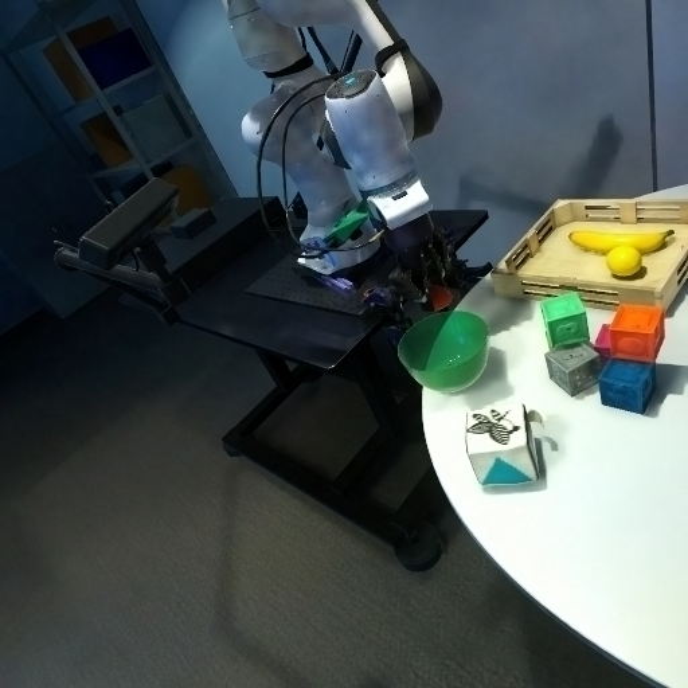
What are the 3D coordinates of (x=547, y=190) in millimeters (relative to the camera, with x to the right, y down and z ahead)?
(748, -565, 1860)

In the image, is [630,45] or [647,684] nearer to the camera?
[647,684]

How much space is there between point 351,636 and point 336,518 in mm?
381

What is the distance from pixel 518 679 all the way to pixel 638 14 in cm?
169.6

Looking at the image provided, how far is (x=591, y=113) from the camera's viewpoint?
159.0cm

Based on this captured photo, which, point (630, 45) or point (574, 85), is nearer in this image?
point (630, 45)

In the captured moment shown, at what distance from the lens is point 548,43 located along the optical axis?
154.0 centimetres

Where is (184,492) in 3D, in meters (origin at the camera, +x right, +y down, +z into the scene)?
(-0.646, 0.602, 2.053)

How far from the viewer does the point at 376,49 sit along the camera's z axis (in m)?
0.729

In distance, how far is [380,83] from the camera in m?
0.634

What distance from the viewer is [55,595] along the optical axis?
1.880 meters

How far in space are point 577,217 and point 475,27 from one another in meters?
0.944

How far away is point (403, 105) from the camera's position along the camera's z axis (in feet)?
2.332

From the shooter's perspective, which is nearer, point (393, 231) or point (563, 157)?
point (393, 231)

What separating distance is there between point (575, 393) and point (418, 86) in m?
0.494

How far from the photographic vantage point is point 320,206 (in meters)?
1.104

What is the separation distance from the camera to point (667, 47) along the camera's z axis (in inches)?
53.53
